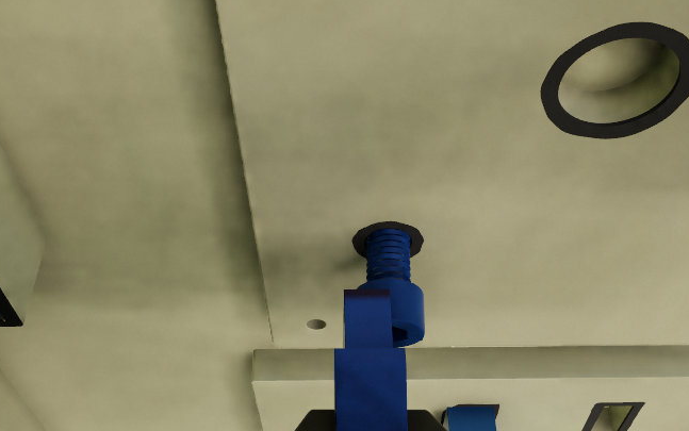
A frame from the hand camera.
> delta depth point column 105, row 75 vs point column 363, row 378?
by 26 mm
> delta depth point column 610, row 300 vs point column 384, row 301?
by 54 mm
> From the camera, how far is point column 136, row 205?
Maybe 153 mm.
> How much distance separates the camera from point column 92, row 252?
Roughly 164 mm.
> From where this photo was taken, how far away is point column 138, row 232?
Point column 138, row 232 sits about 159 mm away.
